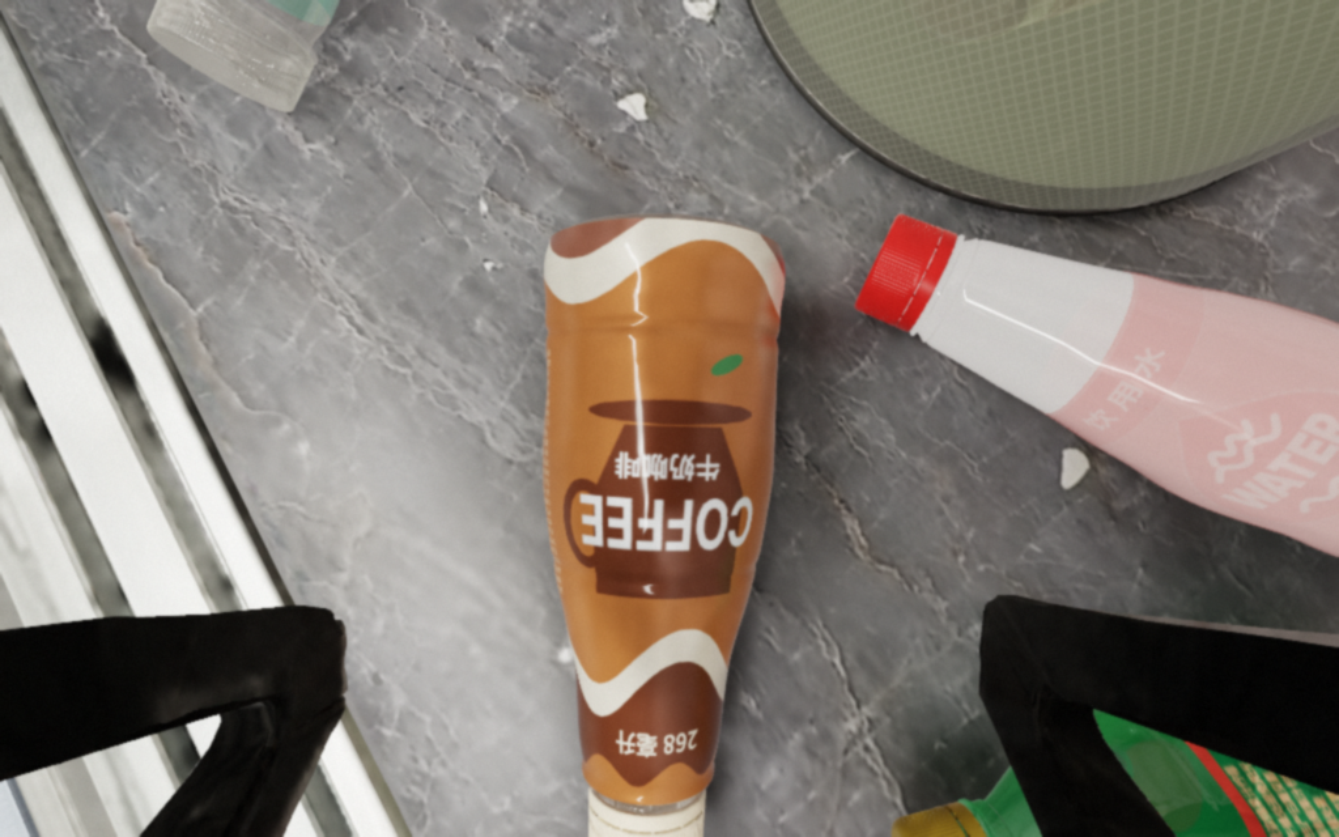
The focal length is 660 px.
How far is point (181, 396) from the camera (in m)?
0.206
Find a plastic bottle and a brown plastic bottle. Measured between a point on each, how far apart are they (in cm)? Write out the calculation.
Plastic bottle: at (1159, 381), depth ≈ 16.2 cm
Brown plastic bottle: at (642, 492), depth ≈ 14.5 cm
Difference across the image ≈ 12.8 cm
Depth difference = 16.2 − 14.5 = 1.7 cm
Distance = √(difference across the image² + depth difference²) = √(12.8² + 1.7²) = 12.9 cm
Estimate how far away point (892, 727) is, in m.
0.195
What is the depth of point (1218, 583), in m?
0.200
